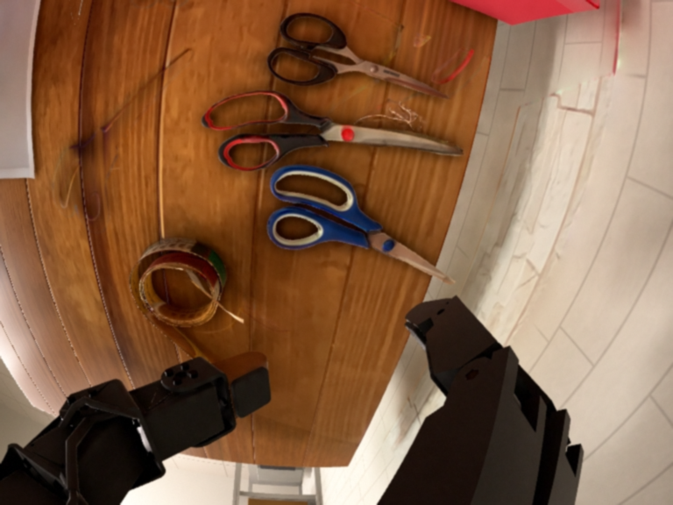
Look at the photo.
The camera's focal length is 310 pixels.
Give me the depth of the blue handled scissors at [407, 255]. Use cm.
Approximately 28.1 cm.
which of the spot at pixel [91, 380] and the black-handled scissors at [399, 78] does the camera see from farther away
The spot at pixel [91, 380].
The coiled measuring tape at [152, 310] or the spot at pixel [469, 5]: which one is nearer the camera?
The spot at pixel [469, 5].
Report the depth value at the spot at pixel [370, 363]. Use cm.
Approximately 35.7 cm.
When you look at this photo, can you tell me which of the two, the spot at pixel [202, 89] or the spot at pixel [141, 382], is positioned farther away from the camera that took it?
The spot at pixel [141, 382].
How far is it from the coiled measuring tape at [152, 310] over to the black-handled scissors at [399, 78] (cm)?
Approximately 30.9 cm.
